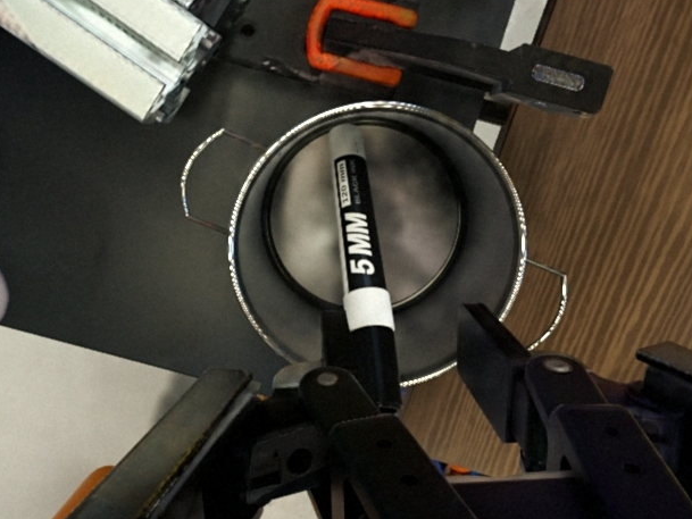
- the surface at (305, 149) vs the surface at (440, 119) nearer: surface at (440, 119)
- the surface at (22, 175) ↔ the surface at (457, 473) distance (millimeters): 874
- the surface at (457, 473) z-depth (millimeters): 969
- nearer the camera, the surface at (438, 455) or the surface at (378, 325): surface at (378, 325)
- the surface at (438, 455) distance from the surface at (378, 325) (millimeters): 155
- estimated 3D distance, the surface at (305, 149) to the surface at (667, 97) (millimeters): 171
